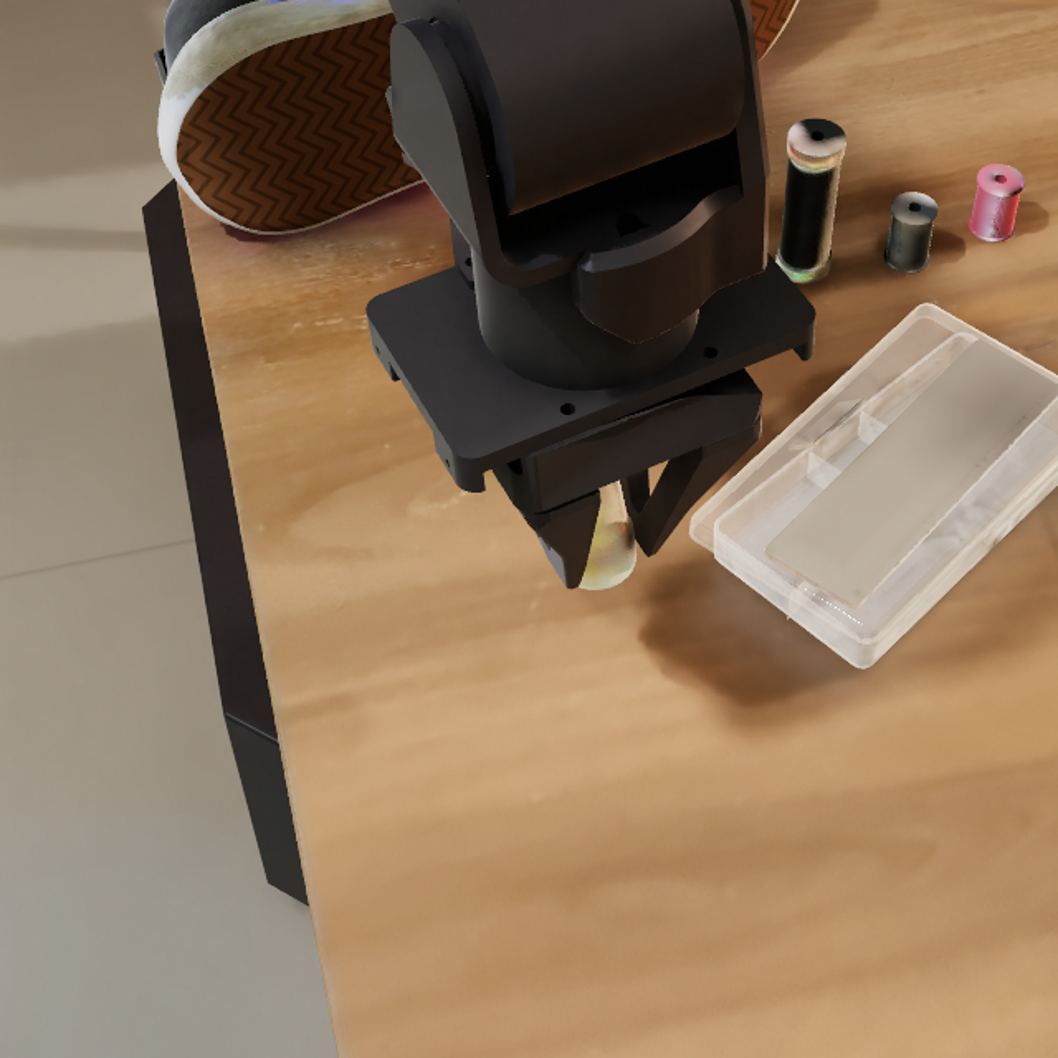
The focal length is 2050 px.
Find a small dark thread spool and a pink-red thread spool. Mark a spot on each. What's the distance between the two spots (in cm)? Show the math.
Small dark thread spool: at (905, 232), depth: about 74.6 cm
Pink-red thread spool: at (996, 210), depth: about 75.9 cm
Difference in the image plane: about 3.7 cm
Depth difference = 75.9 - 74.6 = 1.3 cm
Total distance = sqrt(difference in the image plane^2 + depth difference^2) = sqrt(3.7^2 + 1.3^2) = 3.9 cm
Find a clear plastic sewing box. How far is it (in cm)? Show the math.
Pixel: (938, 397)
Edge pixels: (818, 399), (976, 562)
Size in the image = sqrt((976 - 818)^2 + (562 - 399)^2) = 227 px
Physical size: about 7.6 cm
Depth = focal length * physical size / size in the image = 2050 * 7.6 / 227 = 68.6 cm
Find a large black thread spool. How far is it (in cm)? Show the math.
Pixel: (794, 253)
Edge pixels: (785, 198), (834, 204)
Size in the image = sqrt((834 - 785)^2 + (204 - 198)^2) = 49 px
Physical size: about 1.7 cm
Depth = focal length * physical size / size in the image = 2050 * 1.7 / 49 = 71.1 cm
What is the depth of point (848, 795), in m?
0.619
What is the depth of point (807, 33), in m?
0.854
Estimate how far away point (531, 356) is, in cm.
50.7
